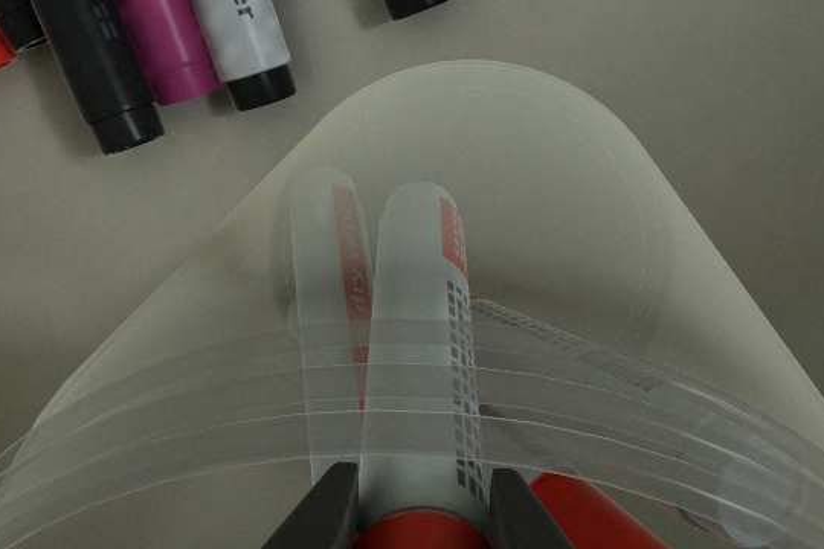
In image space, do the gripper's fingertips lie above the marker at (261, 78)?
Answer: no
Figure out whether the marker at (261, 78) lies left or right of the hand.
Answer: left
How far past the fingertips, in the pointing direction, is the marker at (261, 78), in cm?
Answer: 11.0
